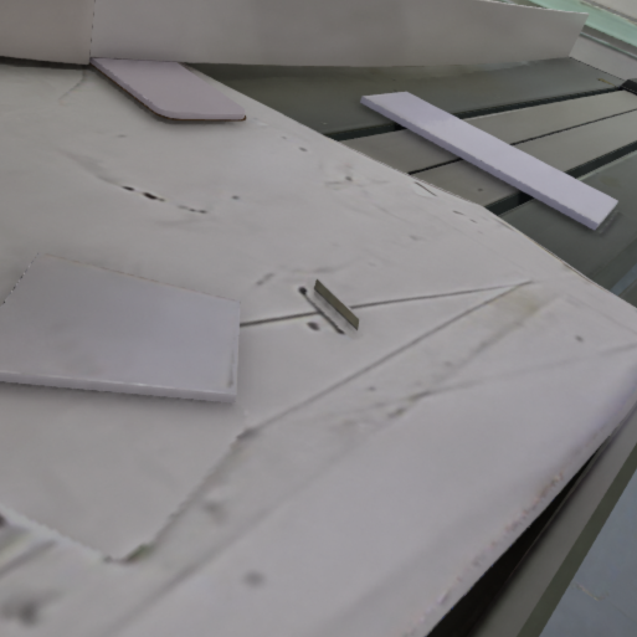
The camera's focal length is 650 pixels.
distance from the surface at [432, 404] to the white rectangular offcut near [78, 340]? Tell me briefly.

Roughly 83 mm in a straight line.

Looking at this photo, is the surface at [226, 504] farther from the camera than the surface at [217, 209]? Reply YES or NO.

NO

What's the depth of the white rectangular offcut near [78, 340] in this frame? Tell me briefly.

Estimated at 139 mm.

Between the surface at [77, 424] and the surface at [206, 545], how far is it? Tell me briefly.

Roughly 36 mm in a straight line.

